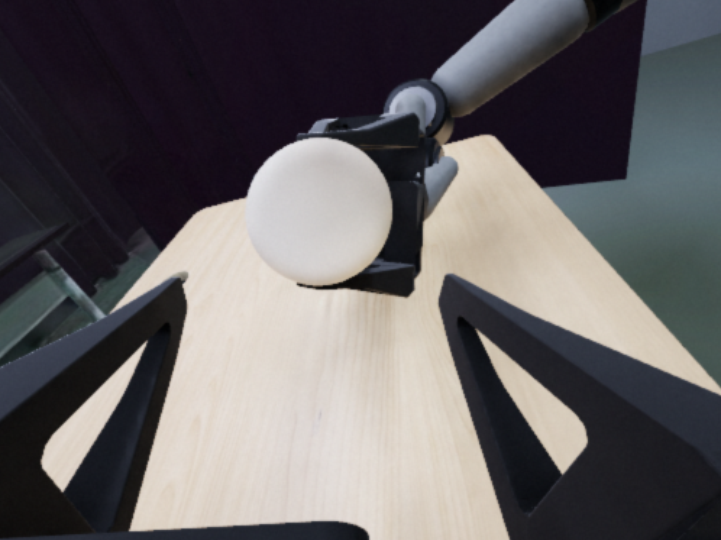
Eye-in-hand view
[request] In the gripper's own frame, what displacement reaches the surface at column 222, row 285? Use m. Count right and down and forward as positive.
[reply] -0.121, +0.227, +0.264
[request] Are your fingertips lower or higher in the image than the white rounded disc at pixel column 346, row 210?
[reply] Lower
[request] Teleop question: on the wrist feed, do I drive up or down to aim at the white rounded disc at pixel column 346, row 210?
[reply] up
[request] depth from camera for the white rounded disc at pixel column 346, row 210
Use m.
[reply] 0.142
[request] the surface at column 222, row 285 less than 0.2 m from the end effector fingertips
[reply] No
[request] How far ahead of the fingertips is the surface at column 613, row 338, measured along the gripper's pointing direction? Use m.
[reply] 0.061
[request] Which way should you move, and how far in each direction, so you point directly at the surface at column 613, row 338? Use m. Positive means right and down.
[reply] +0.208, +0.110
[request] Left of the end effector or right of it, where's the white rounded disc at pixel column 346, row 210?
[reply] right
